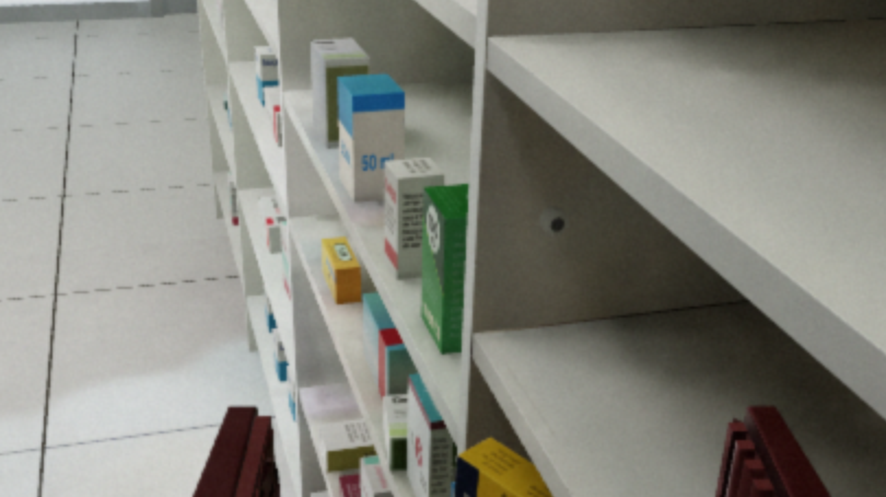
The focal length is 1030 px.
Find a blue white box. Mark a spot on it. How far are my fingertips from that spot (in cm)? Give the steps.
Where the fingertips would meet: at (499, 475), depth ≈ 14.3 cm
Blue white box: at (362, 145), depth ≈ 79.2 cm
Forward = object depth - fingertip depth = 79.2 - 14.3 = 64.9 cm
Right of the fingertips ≈ -6.1 cm
Down from the fingertips ≈ -16.0 cm
Straight-line distance = sqrt(forward^2 + right^2 + down^2) = sqrt(64.9^2 + (-6.1)^2 + (-16.0)^2) = 67.1 cm
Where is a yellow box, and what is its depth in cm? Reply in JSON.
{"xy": [342, 270], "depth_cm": 94.8}
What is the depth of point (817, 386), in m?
0.46
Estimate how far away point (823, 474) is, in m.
0.41
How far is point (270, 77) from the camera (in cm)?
146.3
